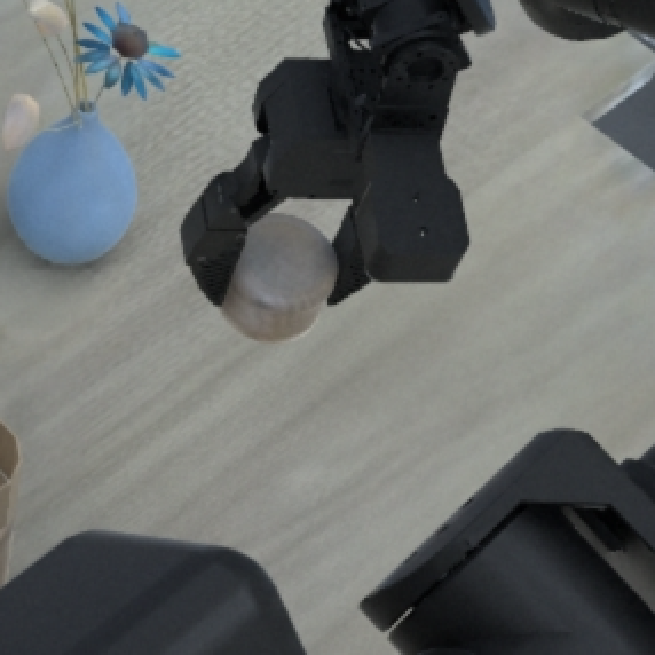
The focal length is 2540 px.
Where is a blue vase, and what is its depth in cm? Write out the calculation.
Pixel: (69, 172)
Endpoints: (18, 235), (125, 151)
Size in pixels = sqrt((125 - 18)^2 + (235 - 151)^2) = 136 px
Real size: about 9.0 cm
Distance from the camera = focal length * real size / size in pixels = 2540 * 9.0 / 136 = 168.1 cm
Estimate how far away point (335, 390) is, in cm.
168.4
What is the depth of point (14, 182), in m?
1.668
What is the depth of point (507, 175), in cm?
186.0
